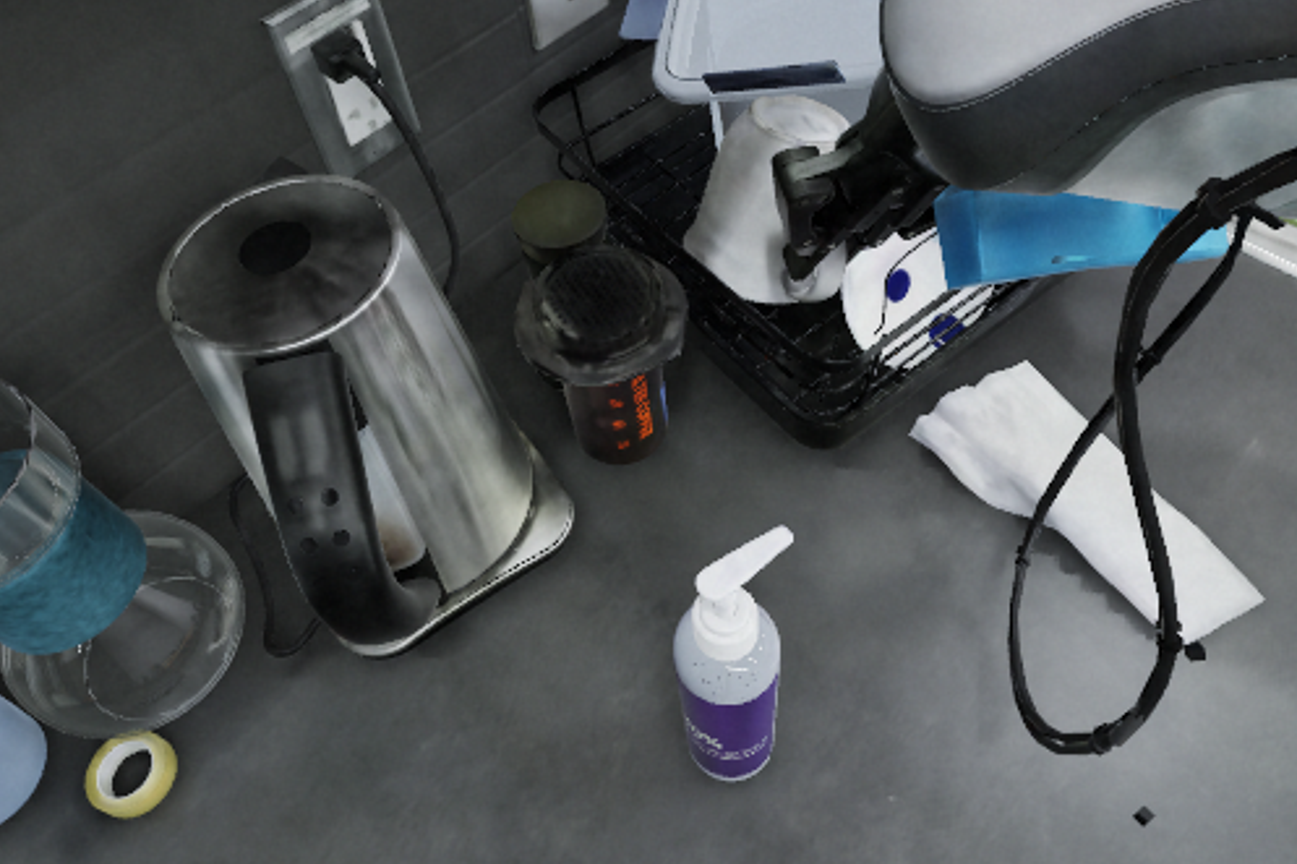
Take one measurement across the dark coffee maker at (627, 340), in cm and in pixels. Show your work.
Actual span ~ 8.8 cm
Edges: (561, 382), (688, 302)
Span in the image = sqrt((688 - 561)**2 + (382 - 302)**2) = 150 px
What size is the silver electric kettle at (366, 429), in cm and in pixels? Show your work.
Actual span ~ 24.7 cm
Edges: (240, 191), (452, 592)
Span in the image = sqrt((452 - 240)**2 + (592 - 191)**2) = 454 px
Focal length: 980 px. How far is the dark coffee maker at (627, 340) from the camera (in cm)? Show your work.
Depth = focal length * actual span / span in the image = 980 * 8.8 / 150 = 57.5 cm
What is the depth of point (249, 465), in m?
0.499
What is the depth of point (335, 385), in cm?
41.6
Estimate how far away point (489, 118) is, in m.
0.656
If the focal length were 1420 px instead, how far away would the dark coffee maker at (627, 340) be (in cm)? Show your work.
Depth = focal length * actual span / span in the image = 1420 * 8.8 / 150 = 83.3 cm
